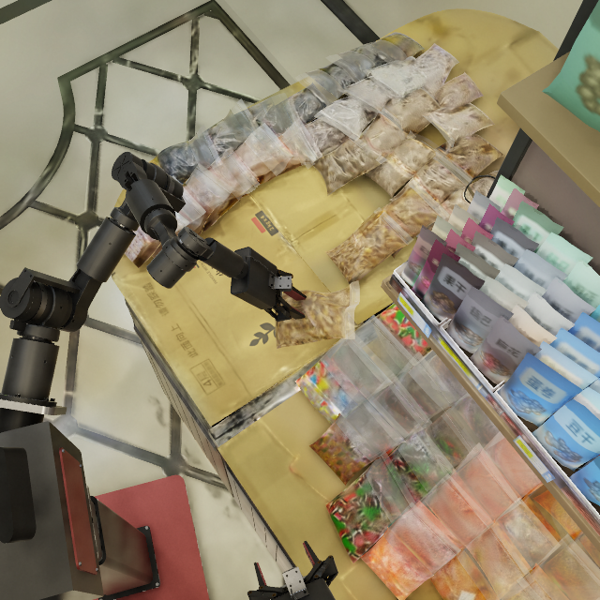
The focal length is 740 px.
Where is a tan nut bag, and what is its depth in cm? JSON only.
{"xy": [324, 314], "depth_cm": 156.8}
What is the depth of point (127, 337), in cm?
271.6
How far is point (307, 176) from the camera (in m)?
2.017
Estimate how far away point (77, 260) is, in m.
2.837
